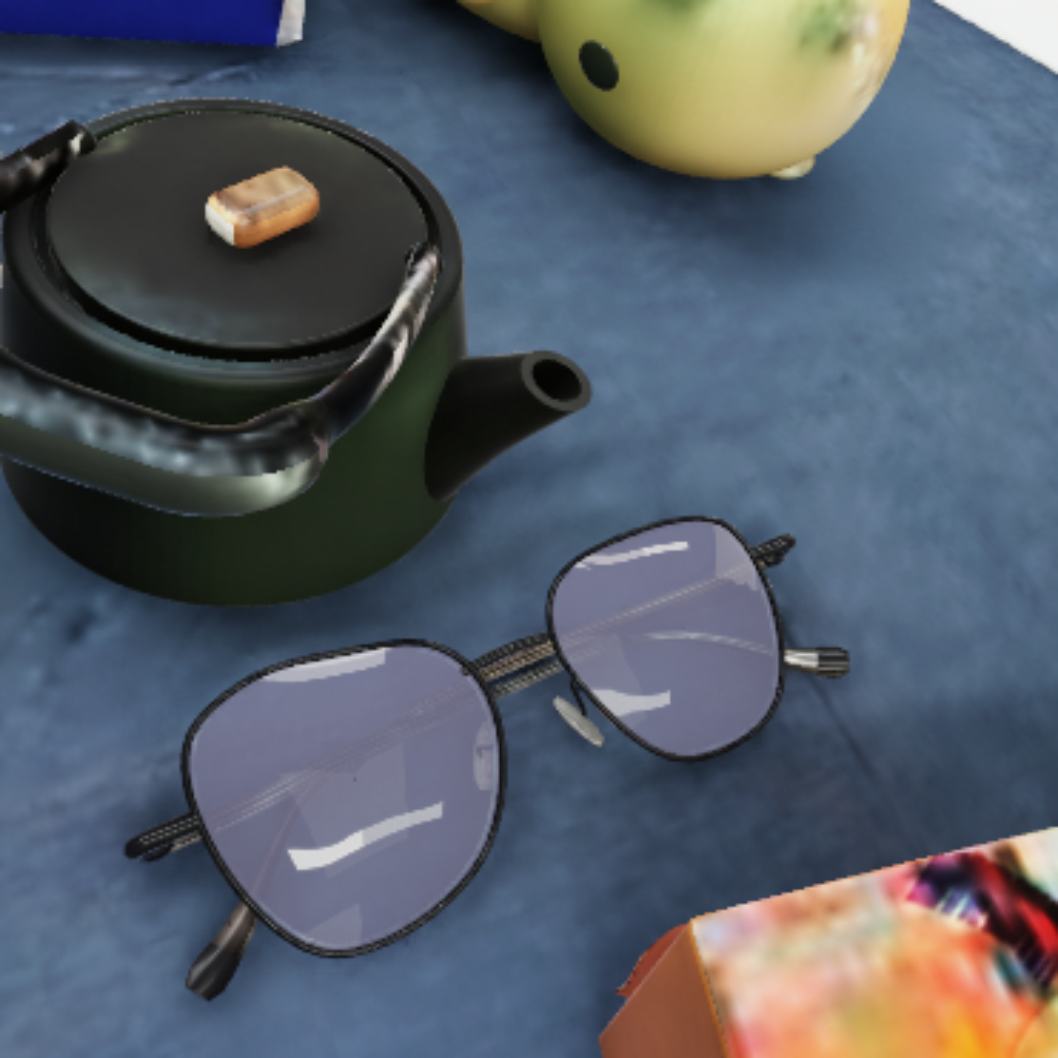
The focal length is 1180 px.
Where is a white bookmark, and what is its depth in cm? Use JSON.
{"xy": [1022, 4], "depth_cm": 49.1}
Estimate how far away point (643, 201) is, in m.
0.343
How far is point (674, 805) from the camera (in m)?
0.224
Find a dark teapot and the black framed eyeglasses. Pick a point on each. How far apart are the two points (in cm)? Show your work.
Dark teapot: at (289, 486), depth ≈ 15.9 cm
Black framed eyeglasses: at (372, 845), depth ≈ 19.4 cm
Difference across the image ≈ 6.0 cm
Depth difference = 19.4 - 15.9 = 3.5 cm
Distance = √(difference across the image² + depth difference²) = √(6.0² + 3.5²) = 6.9 cm
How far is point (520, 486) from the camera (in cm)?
26.4
